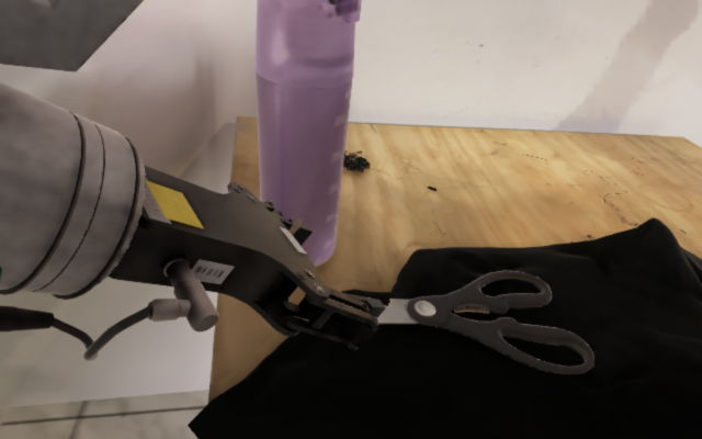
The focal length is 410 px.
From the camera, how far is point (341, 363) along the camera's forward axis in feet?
0.924

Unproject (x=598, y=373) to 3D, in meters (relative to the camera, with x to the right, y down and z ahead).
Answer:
(0.186, 0.116, 0.307)

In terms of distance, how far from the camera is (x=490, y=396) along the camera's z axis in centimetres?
27.2

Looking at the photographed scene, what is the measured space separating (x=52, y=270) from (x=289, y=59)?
0.189 metres

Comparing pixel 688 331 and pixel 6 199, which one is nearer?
pixel 6 199

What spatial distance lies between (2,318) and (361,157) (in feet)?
1.442

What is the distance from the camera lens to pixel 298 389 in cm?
26.8

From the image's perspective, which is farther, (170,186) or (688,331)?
(688,331)

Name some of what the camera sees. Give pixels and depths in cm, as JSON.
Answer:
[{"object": "black handled scissors", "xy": [476, 300], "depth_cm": 32.7}]

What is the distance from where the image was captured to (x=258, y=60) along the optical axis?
27.3 cm

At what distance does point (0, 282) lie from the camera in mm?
109

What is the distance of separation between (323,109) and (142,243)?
0.174 metres

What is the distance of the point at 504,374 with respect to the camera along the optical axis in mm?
285

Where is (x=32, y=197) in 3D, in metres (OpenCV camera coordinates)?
(-0.079, -0.006, 0.101)

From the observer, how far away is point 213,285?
0.553ft

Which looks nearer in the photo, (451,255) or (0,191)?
(0,191)

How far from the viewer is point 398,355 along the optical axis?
0.933 ft

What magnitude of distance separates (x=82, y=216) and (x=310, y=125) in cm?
18.9
